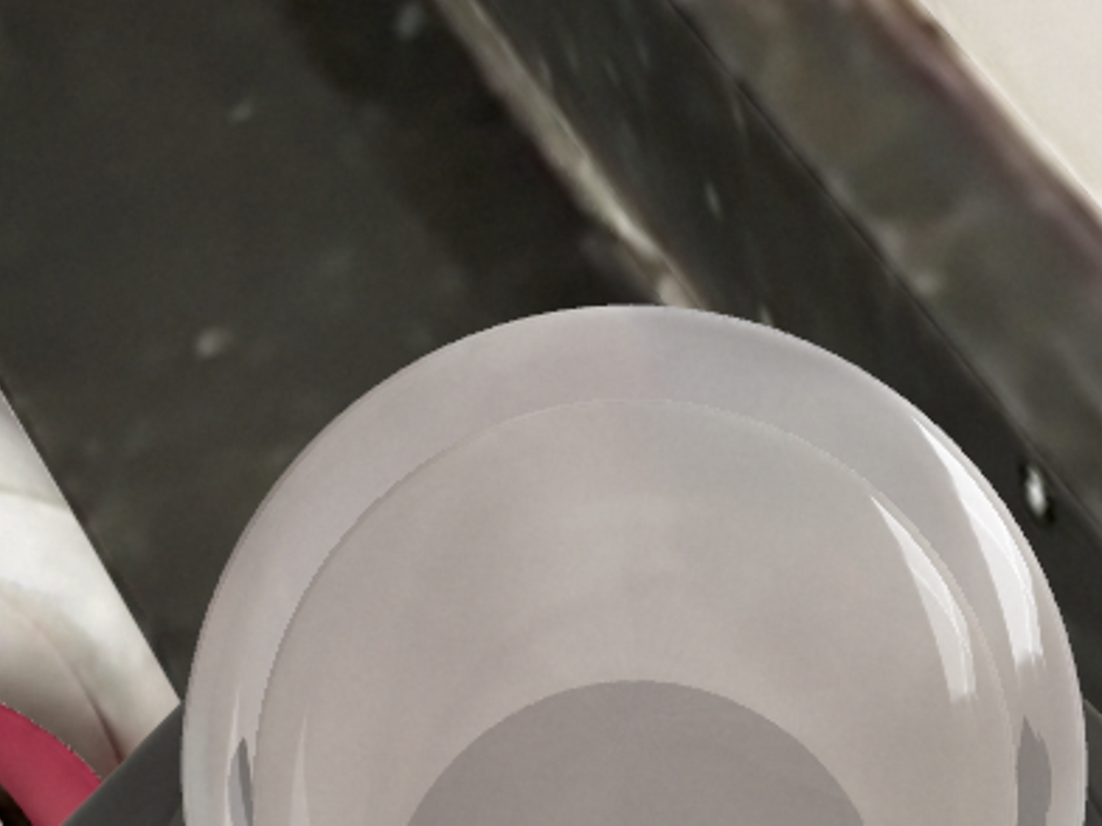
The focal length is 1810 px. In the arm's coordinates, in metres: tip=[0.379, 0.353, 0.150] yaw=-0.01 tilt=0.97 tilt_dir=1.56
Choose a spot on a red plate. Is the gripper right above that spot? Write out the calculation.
Red plate: pixel (40, 754)
Going straight down, the gripper lands: below the image
Error right in the image ≈ -0.125 m
Error up in the image ≈ 0.048 m
Image right, in the arm's axes = (cos(yaw), sin(yaw)) = (cos(-0.01), sin(-0.01)) = (1.000, -0.010)
Image up, in the arm's axes = (-sin(yaw), cos(yaw)) = (0.010, 1.000)
Move = error right × image right + error up × image up = -0.125 × (1.000, -0.010) + 0.048 × (0.010, 1.000) = (-0.125, 0.049) m
New position = tip + move = (0.379, 0.353) + (-0.125, 0.049) = (0.254, 0.402) m
Length of the move = √((-0.125)² + 0.049²) = 0.134 m
Lined up (within 0.02 m)? 0.134 ≥ 0.02, so no
